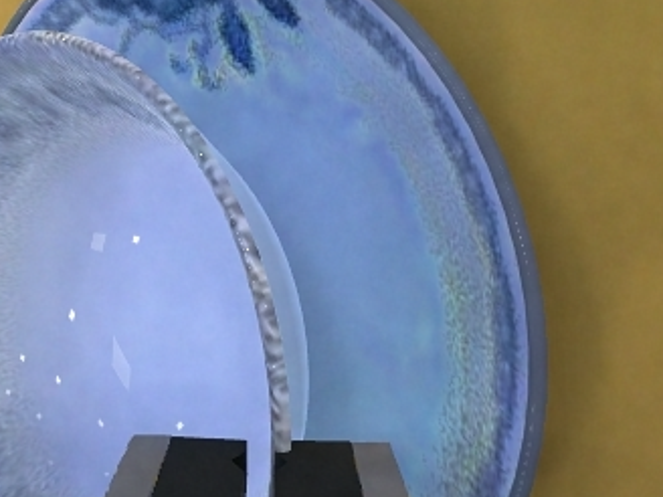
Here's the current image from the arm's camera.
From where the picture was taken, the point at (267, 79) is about 142 mm away.
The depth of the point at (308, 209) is 145 mm.
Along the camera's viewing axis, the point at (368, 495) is 75 mm out.
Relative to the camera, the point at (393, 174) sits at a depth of 130 mm.
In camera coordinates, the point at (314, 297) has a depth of 148 mm.
